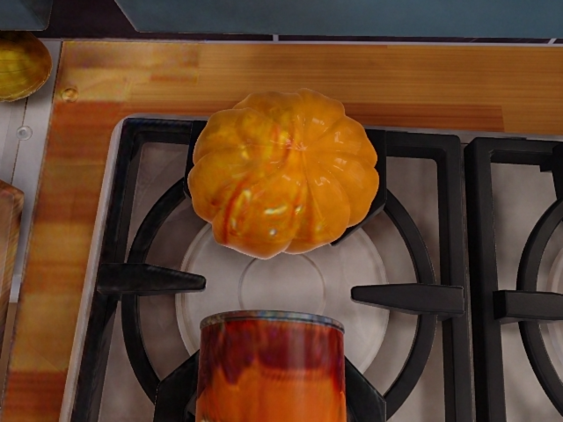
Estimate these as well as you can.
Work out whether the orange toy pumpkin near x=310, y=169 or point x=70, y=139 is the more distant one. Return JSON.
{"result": "point x=70, y=139"}
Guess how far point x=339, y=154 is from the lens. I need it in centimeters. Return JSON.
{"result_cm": 15.6}
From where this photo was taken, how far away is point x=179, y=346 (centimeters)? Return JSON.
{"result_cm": 19.1}
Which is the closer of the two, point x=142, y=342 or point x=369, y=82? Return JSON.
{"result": "point x=142, y=342"}
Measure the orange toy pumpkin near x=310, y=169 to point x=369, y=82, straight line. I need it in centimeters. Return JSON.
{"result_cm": 10.4}
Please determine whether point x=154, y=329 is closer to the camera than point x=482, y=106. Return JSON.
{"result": true}
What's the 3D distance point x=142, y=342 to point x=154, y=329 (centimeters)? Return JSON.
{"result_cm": 1.5}
